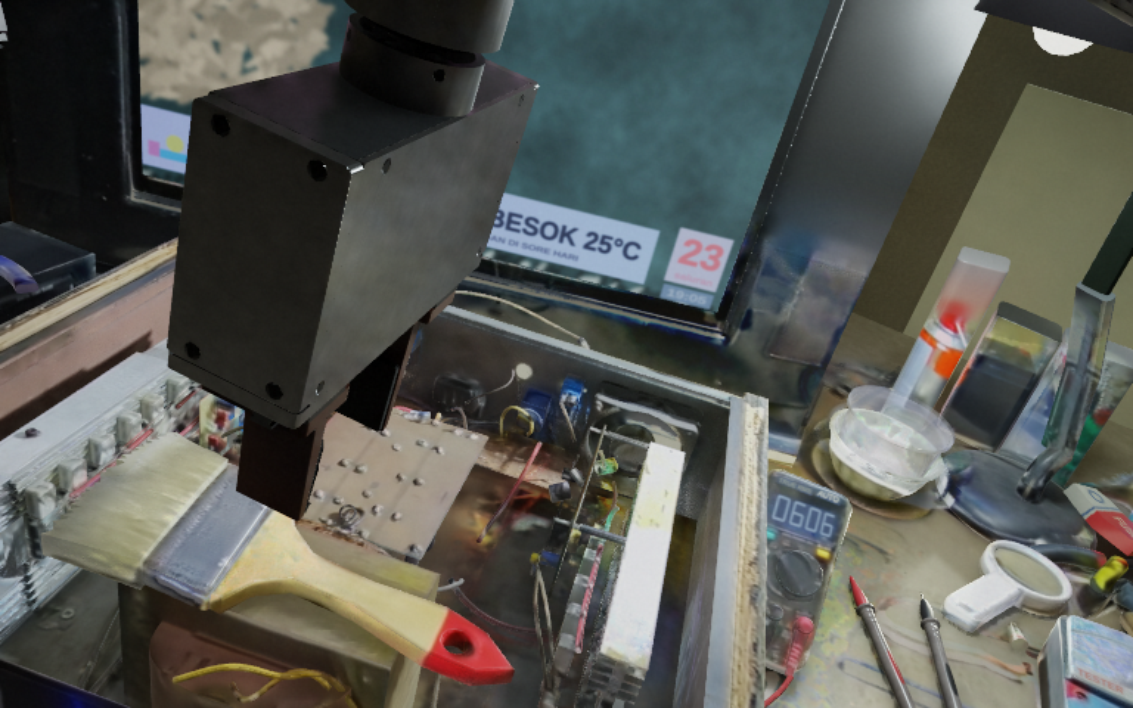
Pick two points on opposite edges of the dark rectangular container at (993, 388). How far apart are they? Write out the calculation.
Physical size ~ 15.5 cm
Opposite edges: (965, 440), (1034, 314)
Size in the image = sqrt((1034 - 965)**2 + (440 - 314)**2) = 144 px
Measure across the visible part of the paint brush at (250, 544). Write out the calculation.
Physical size ~ 19.5 cm
Opposite edges: (90, 486), (480, 628)
Size in the image = sqrt((480 - 90)**2 + (628 - 486)**2) = 415 px
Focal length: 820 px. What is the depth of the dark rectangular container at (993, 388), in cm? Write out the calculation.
Depth = focal length * physical size / size in the image = 820 * 15.5 / 144 = 88.3 cm
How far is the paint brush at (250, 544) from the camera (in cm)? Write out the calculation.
Depth = focal length * physical size / size in the image = 820 * 19.5 / 415 = 38.5 cm
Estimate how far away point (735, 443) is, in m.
0.538
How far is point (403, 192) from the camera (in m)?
0.230
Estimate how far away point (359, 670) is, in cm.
35.7
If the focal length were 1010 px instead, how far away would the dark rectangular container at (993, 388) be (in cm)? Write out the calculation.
Depth = focal length * physical size / size in the image = 1010 * 15.5 / 144 = 108.7 cm
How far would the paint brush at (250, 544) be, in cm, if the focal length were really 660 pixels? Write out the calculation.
Depth = focal length * physical size / size in the image = 660 * 19.5 / 415 = 31.0 cm
